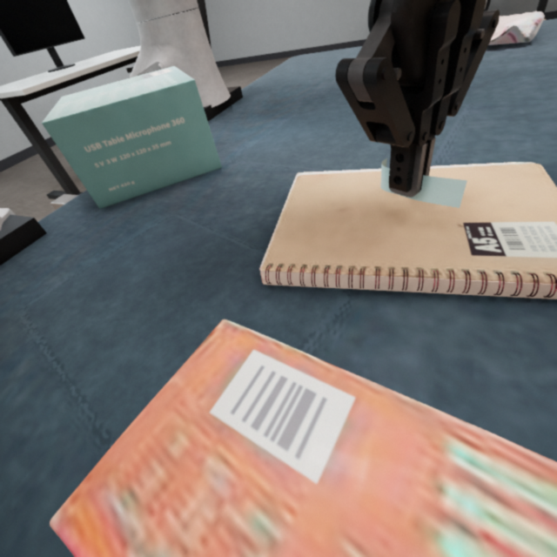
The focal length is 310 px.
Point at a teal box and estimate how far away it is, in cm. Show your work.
Pixel: (164, 133)
Edge pixels: (65, 158), (204, 111)
Size in pixels = √((204 - 65)² + (158 - 111)²) = 147 px
Actual size ≈ 16.0 cm
Distance = focal length · actual size / size in pixels = 310 · 16.0 / 147 = 33.7 cm
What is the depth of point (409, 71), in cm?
16.1
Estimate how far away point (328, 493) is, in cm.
8.9
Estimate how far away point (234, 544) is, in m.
0.08
